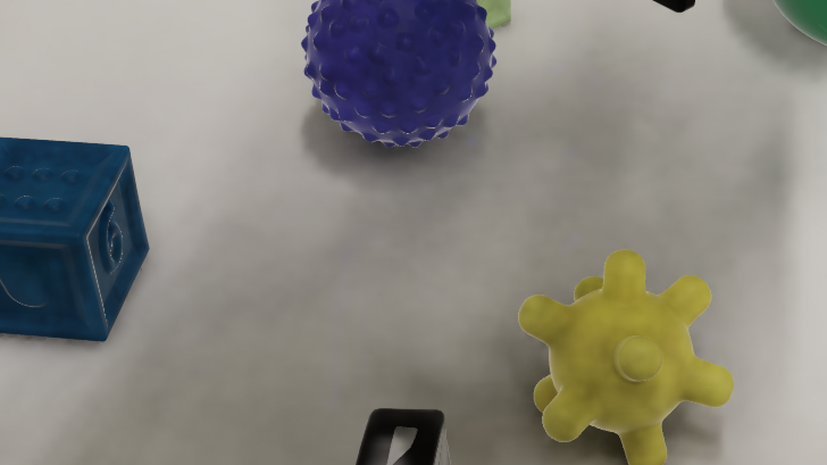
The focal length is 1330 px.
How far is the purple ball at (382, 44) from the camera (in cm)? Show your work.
True size ≈ 8.3 cm
Edge pixels: (307, 22), (491, 76)
Apparent size = √((491 − 307)² + (76 − 22)²) = 192 px
Depth = focal length × true size ÷ apparent size = 1330 × 8.3 ÷ 192 = 57.5 cm
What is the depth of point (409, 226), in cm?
56.1
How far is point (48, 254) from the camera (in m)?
0.48
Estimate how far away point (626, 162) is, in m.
0.60
